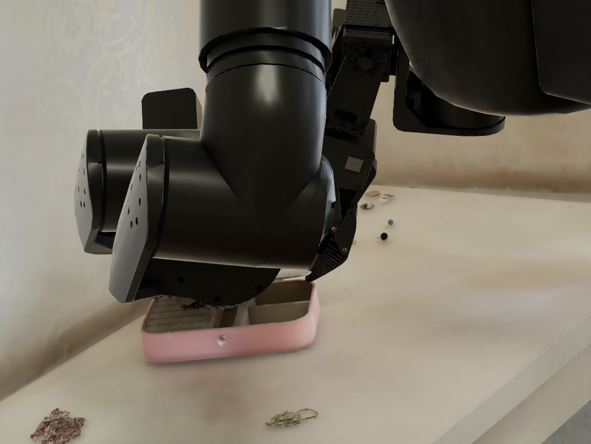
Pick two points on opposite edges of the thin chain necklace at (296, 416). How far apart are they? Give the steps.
Actual span ≈ 4.5 cm
Endpoints: (265, 423), (317, 412)
Span in the image = √((317 - 265)² + (423 - 412)²) = 53 px
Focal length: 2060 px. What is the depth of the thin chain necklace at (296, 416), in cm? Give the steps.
Depth = focal length × actual span / span in the image = 2060 × 4.5 / 53 = 174.9 cm
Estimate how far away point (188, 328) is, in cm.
188.4
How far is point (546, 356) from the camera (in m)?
1.80
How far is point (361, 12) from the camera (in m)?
1.76
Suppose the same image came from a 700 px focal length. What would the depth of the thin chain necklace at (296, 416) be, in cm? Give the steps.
Depth = focal length × actual span / span in the image = 700 × 4.5 / 53 = 59.4 cm
